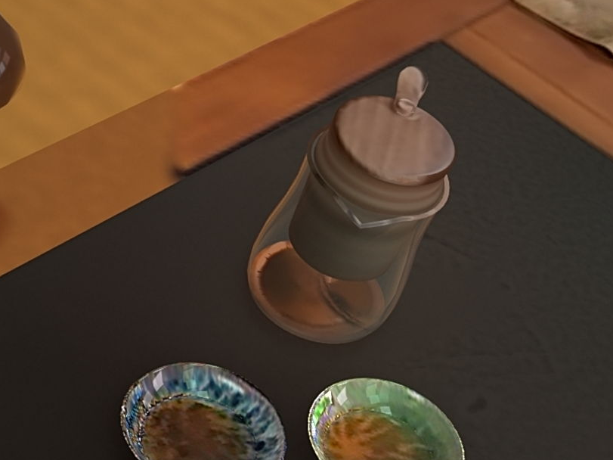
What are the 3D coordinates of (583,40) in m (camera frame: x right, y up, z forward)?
(0.218, 0.149, 1.170)

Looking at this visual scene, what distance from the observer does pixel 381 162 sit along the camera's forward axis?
76.4 centimetres

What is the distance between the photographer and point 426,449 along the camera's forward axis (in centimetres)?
78.6

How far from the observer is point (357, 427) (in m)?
0.784

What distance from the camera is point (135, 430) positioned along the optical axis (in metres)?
0.736

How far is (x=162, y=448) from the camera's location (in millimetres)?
735

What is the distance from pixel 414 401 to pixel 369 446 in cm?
3.9

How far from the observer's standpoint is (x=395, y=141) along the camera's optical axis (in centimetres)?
78.1

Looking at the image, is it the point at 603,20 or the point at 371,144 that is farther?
the point at 603,20

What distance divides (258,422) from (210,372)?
36 millimetres

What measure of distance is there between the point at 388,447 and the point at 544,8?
525 millimetres

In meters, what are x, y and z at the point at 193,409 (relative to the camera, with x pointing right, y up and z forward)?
(-0.058, -0.092, 0.760)

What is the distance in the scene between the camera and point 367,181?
0.769 metres

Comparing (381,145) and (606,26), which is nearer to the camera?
(381,145)

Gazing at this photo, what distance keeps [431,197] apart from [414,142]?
3.1 centimetres

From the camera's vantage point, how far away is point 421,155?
30.67 inches
